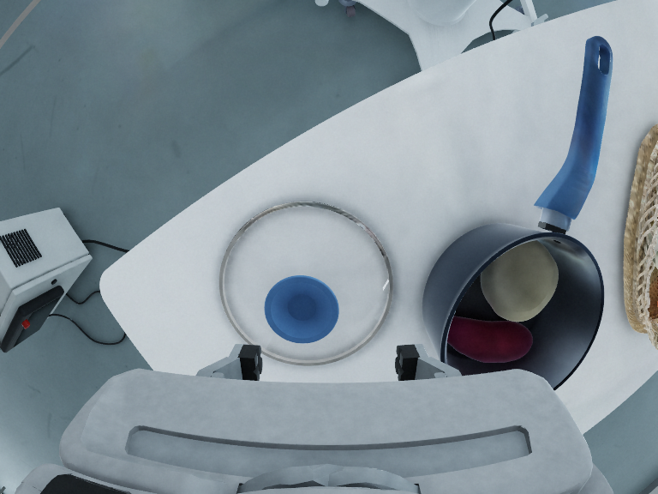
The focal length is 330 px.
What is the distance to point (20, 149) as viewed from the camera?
38.19 inches

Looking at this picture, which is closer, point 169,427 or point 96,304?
point 169,427

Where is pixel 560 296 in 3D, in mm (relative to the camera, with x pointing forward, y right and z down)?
(295, 247, 53)

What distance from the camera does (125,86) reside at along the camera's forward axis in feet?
3.08

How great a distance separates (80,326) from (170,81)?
3.542 ft

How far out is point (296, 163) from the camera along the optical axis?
29.2 cm

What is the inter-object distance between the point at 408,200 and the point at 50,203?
142.5cm

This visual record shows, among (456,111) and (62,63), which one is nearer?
(456,111)

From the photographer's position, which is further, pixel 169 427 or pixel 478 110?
pixel 478 110

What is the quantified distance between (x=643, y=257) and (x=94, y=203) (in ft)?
4.86

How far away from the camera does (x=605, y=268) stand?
319mm

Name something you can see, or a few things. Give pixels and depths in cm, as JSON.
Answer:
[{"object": "control box", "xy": [49, 250], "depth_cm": 86.2}, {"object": "purple red sweet potato", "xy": [504, 344], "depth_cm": 29.0}, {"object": "glass lid", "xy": [331, 293], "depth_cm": 26.2}]

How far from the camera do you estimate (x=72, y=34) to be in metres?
0.87

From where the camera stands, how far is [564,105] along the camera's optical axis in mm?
275

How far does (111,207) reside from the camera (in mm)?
1041

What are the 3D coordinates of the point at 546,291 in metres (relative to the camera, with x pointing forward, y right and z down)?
(0.259, 0.198, 0.040)

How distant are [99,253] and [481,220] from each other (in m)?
1.29

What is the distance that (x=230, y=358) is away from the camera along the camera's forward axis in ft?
0.54
